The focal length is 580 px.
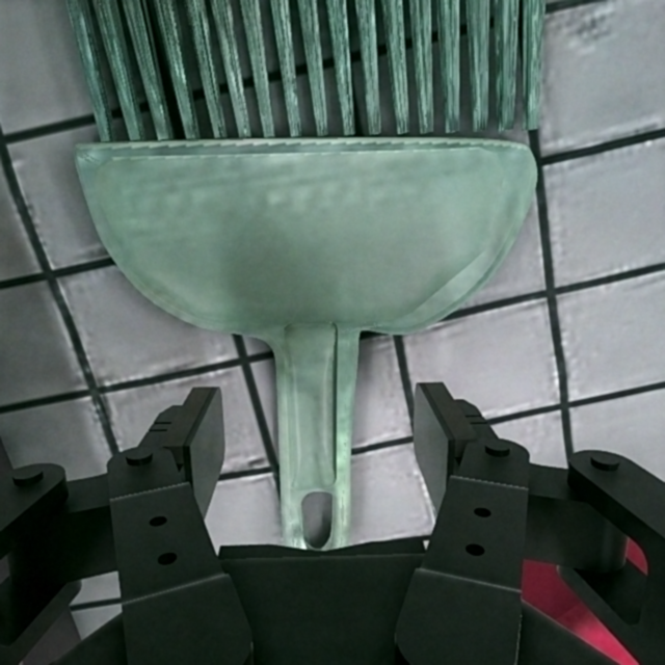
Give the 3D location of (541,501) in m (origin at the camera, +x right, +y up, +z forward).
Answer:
(0.038, -0.031, 0.106)

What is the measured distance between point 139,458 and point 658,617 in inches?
3.53

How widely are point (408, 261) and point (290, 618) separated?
103 millimetres

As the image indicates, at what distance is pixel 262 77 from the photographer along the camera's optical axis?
0.476ft

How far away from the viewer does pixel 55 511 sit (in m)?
0.102

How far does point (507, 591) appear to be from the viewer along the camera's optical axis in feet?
0.211

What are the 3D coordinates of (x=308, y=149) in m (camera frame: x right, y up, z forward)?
(-0.006, 0.047, 0.148)

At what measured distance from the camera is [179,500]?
87mm

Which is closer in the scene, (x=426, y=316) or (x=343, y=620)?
(x=343, y=620)

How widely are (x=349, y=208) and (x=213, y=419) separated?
0.064 meters

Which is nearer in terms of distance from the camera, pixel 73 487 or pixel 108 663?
pixel 108 663

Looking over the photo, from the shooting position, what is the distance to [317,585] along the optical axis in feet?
0.255

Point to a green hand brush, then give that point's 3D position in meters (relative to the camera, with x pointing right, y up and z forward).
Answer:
[366, 250], at (0.009, 0.022, 0.154)

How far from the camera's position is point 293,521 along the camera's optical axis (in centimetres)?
17.9

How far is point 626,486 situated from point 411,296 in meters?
0.076

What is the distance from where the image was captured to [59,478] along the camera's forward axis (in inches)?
4.08

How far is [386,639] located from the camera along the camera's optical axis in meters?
0.069

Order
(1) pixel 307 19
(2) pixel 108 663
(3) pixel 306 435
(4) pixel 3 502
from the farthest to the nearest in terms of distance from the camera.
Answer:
(3) pixel 306 435
(1) pixel 307 19
(4) pixel 3 502
(2) pixel 108 663
